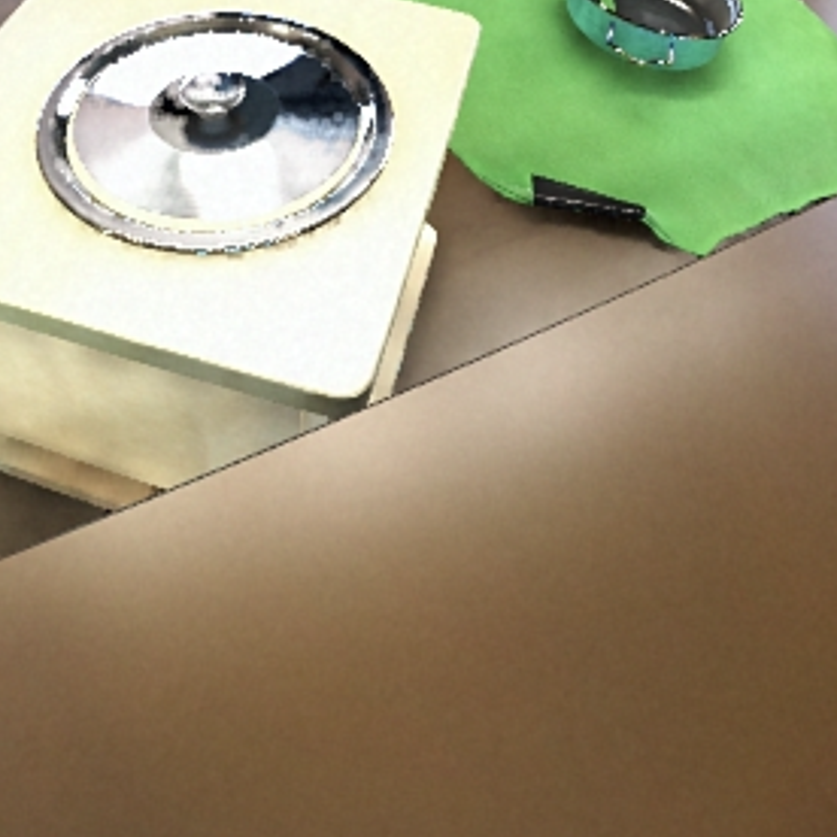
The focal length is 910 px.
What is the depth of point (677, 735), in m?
0.139
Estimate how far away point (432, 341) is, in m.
0.338
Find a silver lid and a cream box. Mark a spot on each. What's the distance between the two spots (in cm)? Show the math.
Silver lid: pixel (268, 116), depth ≈ 23.9 cm
Cream box: pixel (122, 347), depth ≈ 20.6 cm
Difference across the image ≈ 7.0 cm
Depth difference = 23.9 − 20.6 = 3.3 cm
Total distance = √(difference across the image² + depth difference²) = √(7.0² + 3.3²) = 7.7 cm
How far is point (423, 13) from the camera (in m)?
0.274
